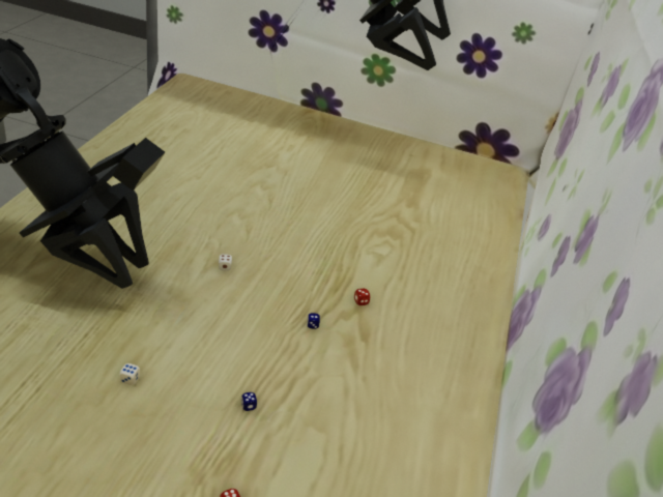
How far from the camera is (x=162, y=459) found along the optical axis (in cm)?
58.9

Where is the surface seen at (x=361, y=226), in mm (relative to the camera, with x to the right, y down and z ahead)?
(37, -28, 900)

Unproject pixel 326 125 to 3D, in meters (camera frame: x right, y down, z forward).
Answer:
(-0.007, -0.191, 1.104)

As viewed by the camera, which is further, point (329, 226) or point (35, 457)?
point (329, 226)

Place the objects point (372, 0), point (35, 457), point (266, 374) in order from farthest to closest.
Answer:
point (372, 0)
point (266, 374)
point (35, 457)

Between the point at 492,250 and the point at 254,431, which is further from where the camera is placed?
the point at 492,250

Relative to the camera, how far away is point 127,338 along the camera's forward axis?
69.1cm

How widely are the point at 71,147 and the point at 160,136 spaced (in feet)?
1.16

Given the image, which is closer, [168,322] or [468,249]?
[168,322]

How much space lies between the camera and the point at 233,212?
34.77 inches

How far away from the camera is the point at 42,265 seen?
75.6cm

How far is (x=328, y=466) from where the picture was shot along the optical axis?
1.990ft

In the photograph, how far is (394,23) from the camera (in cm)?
84.1

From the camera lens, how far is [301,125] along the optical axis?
109.2 cm

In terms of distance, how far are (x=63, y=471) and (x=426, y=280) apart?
0.44 meters

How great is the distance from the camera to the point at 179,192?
2.960 feet

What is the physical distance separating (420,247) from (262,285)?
21.4 cm

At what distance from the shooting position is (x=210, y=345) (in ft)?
2.29

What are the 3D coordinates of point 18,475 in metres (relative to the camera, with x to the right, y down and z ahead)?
(-0.247, 0.179, 0.558)

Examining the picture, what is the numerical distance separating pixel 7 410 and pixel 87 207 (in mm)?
188

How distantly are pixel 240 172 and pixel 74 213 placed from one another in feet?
1.09

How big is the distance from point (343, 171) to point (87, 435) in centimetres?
53.3

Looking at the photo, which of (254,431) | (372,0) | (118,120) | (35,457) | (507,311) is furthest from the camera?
(118,120)
